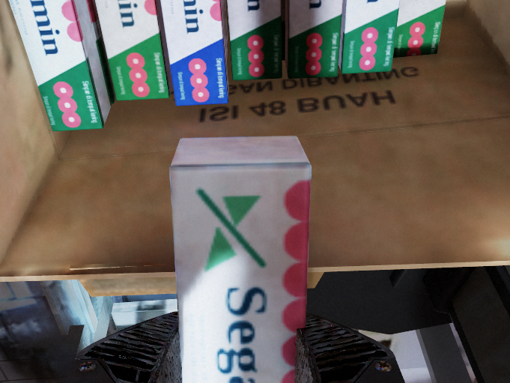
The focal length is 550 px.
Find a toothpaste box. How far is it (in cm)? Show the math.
Location: (264, 243)
Edges: (177, 313), (306, 313)
Apparent size = 306 − 177 = 129 px
Real size ≈ 4.3 cm
Depth = focal length × real size / apparent size = 550 × 4.3 / 129 = 18.3 cm
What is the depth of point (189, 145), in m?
0.19
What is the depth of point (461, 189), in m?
0.37
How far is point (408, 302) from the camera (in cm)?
115.5
